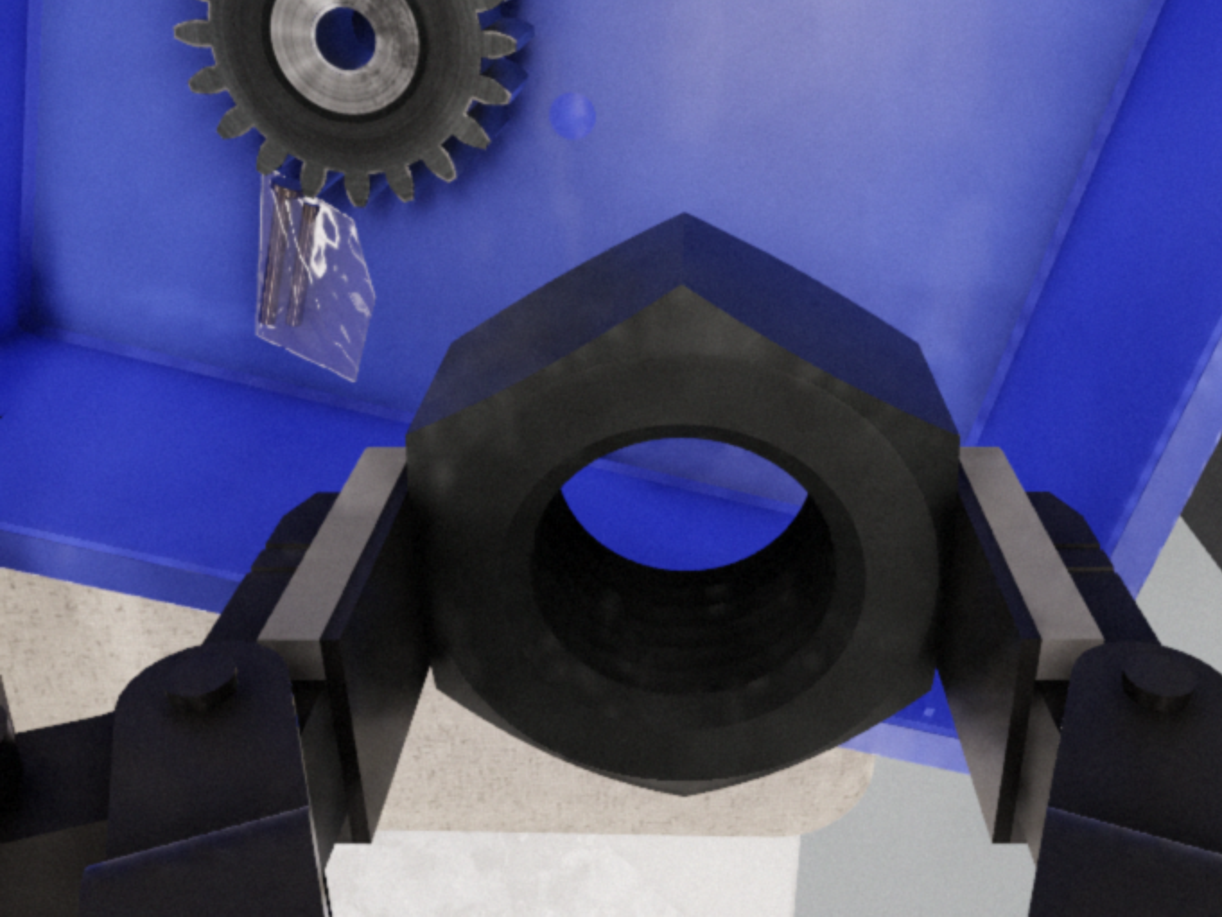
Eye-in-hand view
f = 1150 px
Q1. Tell me how far into the scene the big gear seen at <379, 135> sits, measured from the camera. (in centimetres)
A1. 17.3

Q2. Any idea how far the big black nut seen at <680, 286> is from the big gear seen at <379, 135>? (in centimetres)
A2. 8.7

Q3. Can you tell how far the big black nut seen at <680, 286> is from the camera? (in centimetres)
A3. 10.6

Q4. Width of the big black nut seen at <680, 286> please. (in centimetres)
A4. 5.9

